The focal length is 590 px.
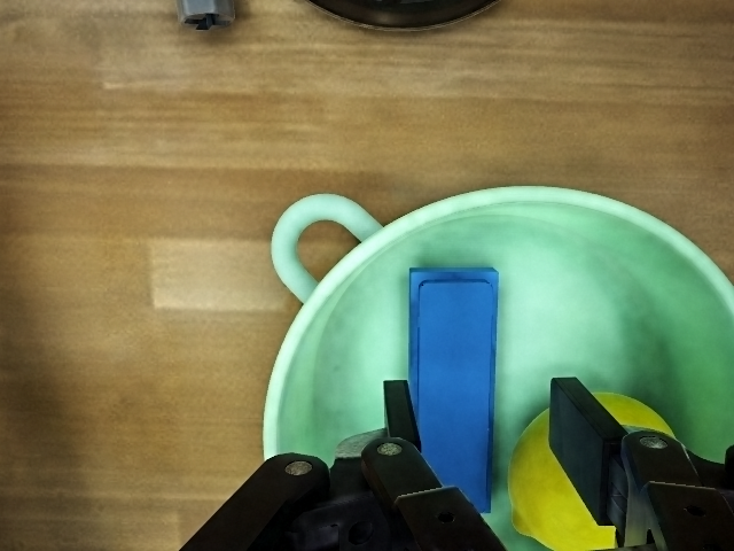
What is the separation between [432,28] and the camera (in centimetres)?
20.7

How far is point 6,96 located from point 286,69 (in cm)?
10.2

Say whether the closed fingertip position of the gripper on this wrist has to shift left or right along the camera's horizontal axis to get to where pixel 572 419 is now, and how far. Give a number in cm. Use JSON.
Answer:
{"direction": "right", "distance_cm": 2.0}

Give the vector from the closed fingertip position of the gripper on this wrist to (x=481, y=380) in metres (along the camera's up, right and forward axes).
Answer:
(0.000, 0.010, 0.046)

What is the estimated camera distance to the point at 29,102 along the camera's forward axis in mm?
214

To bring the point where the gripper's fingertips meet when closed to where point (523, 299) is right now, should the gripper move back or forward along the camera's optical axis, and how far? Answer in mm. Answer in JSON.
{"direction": "forward", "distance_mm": 55}

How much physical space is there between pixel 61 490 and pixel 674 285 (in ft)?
0.807

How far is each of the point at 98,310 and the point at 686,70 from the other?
0.236 metres

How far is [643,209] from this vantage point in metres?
0.221

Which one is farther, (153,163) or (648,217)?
(153,163)

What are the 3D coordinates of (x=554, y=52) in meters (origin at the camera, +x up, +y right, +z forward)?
(0.080, 0.067, 0.211)

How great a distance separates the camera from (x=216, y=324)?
0.751 ft

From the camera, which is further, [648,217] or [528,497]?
[528,497]

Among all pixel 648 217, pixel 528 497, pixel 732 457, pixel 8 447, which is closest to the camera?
pixel 732 457

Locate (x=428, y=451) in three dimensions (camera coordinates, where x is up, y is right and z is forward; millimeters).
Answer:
(-66, 23, 220)

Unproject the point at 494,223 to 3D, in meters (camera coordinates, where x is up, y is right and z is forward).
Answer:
(0.019, 0.047, 0.216)

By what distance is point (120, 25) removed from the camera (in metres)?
0.209

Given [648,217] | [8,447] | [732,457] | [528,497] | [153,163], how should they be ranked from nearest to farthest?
1. [732,457]
2. [648,217]
3. [528,497]
4. [153,163]
5. [8,447]

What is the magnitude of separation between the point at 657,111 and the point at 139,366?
0.715 ft

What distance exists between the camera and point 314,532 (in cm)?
11.4

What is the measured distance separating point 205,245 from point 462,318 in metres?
0.100

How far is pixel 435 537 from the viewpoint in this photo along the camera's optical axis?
0.087 m

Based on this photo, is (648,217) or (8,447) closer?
(648,217)

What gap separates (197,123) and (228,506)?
152mm

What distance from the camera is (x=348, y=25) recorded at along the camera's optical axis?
20.9 centimetres

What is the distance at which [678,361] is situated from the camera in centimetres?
21.2

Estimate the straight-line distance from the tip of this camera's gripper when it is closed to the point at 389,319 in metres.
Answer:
0.064
